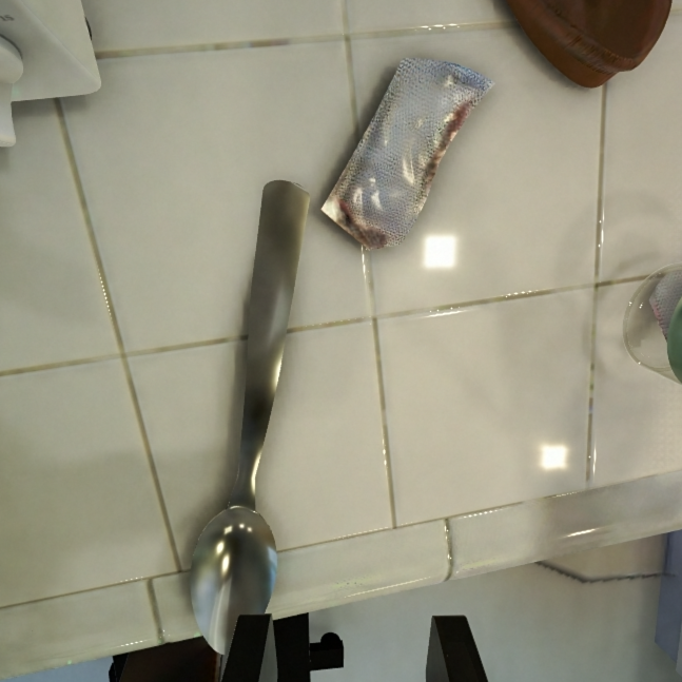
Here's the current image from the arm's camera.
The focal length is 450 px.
By how much, and which way, is the silver metal spoon seen at [245, 567] off to the side of the gripper? Reply in plain English.
Around 48 mm to the left.

Tell me the sideways distance I'd have to cover to line up with pixel [79, 135]. Reply in plain English.
I'd say 100 mm to the left.

camera view, up or down, to get the fingers pointed at pixel [436, 132]
Reply in plain English.
Shift up, then it points at pixel [436, 132].

My fingers need to get to pixel [28, 306]. Left or right, up or down, forward or back, by how much each? Reply in plain English.
Estimate: 128 mm to the left, 57 mm up and 104 mm forward.

Find the left/right offset of pixel [436, 132] relative to the tips of the gripper. Reply in plain English.
It's 37 mm to the right.

what is distance of the silver metal spoon seen at [245, 567] to the camera
Reply in plain English.
I'd say 224 mm.

How far ahead of the fingertips, along the approach axis, is pixel [436, 132]? Reply in plain English.
124 mm along the approach axis.

How far forward along the tool axis does pixel [79, 135] sit relative to the gripper's fingertips? Reply in plain English.
Still 114 mm.

